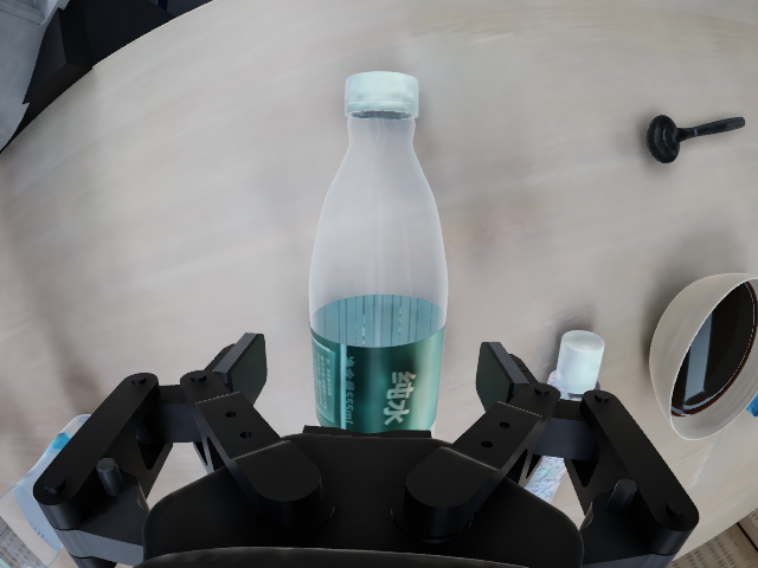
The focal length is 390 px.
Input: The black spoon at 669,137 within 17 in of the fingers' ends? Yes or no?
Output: yes
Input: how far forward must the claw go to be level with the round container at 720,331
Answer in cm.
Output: 2.9 cm
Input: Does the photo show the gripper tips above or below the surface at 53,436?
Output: above
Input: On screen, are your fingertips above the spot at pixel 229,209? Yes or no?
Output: no
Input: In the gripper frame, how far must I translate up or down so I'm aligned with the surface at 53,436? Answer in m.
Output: down 0.142 m
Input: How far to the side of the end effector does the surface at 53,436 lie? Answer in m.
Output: left 0.314 m
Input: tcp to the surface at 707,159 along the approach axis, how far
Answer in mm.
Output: 57 mm
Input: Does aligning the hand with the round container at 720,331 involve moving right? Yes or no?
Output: yes
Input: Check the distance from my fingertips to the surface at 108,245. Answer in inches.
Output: 7.3 in
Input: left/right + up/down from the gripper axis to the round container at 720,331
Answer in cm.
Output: right 23.0 cm / down 1.0 cm
